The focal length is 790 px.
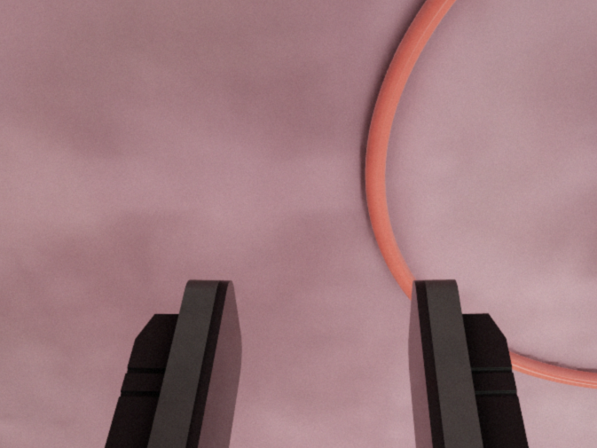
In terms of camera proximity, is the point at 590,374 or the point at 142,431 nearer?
the point at 142,431

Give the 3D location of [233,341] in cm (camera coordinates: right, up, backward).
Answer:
(-1.1, -1.9, -13.3)

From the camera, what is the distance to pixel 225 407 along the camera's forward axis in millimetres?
126

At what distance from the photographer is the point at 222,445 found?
0.124 metres

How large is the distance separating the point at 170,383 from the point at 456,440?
4.0cm

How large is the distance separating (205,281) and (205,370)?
0.058ft

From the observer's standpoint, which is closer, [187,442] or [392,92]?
[187,442]

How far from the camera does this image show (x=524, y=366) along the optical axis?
0.193m

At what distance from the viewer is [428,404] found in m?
0.108

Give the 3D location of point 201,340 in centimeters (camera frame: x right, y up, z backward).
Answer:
(-1.4, -1.7, -11.8)

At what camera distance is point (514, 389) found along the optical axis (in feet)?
0.374

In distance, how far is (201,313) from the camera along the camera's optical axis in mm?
122

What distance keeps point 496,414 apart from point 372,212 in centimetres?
5.9

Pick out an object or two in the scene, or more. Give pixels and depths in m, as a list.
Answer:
- orange ring [434,5]: 0.128 m

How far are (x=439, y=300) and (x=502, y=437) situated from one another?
0.023 meters

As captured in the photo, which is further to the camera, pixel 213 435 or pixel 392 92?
pixel 392 92

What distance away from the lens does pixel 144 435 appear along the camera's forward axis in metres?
0.112

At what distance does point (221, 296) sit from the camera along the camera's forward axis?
0.124 metres
